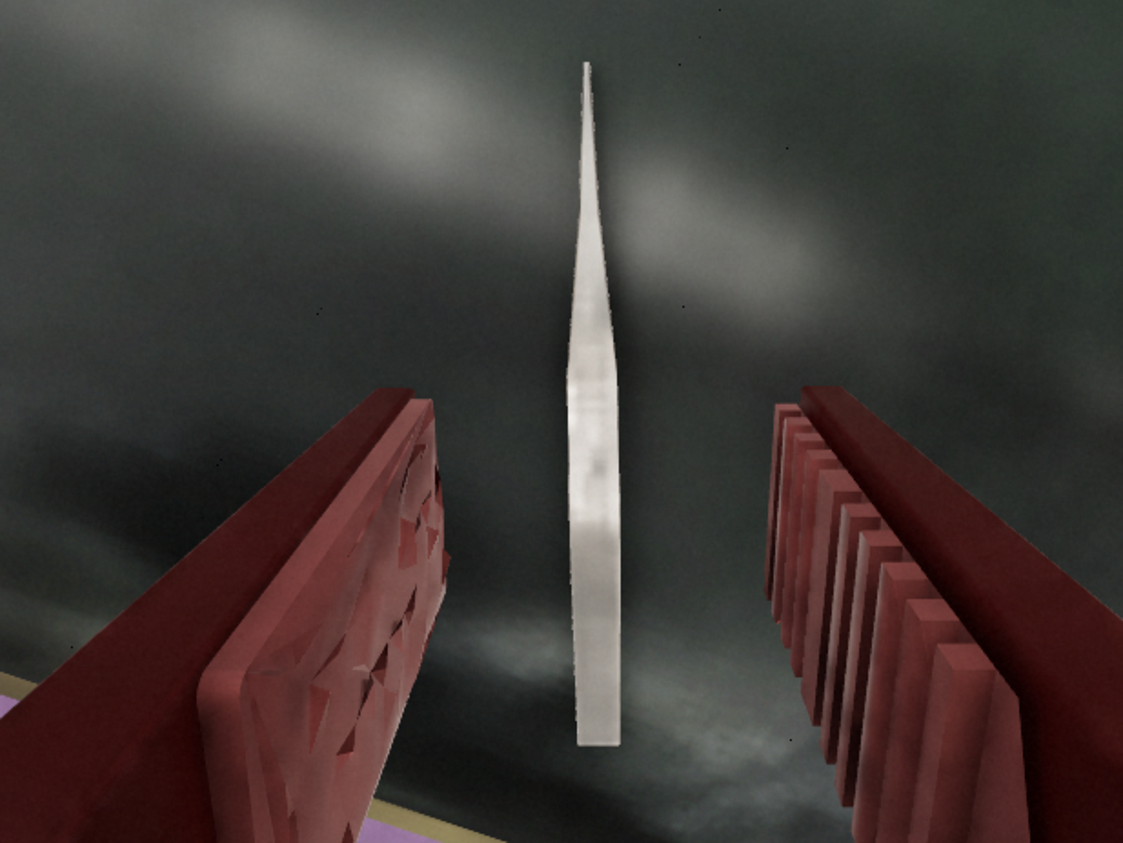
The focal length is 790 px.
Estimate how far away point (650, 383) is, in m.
0.137
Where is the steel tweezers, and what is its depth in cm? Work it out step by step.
Pixel: (590, 457)
Endpoints: (585, 62), (599, 744)
Apparent span = √((599 - 585)² + (744 - 62)²) = 682 px
Real span ≈ 12.3 cm
Distance from the camera = focal length × real span / apparent span = 790 × 12.3 / 682 = 14.2 cm
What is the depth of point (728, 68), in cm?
12.2
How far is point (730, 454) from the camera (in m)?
0.141
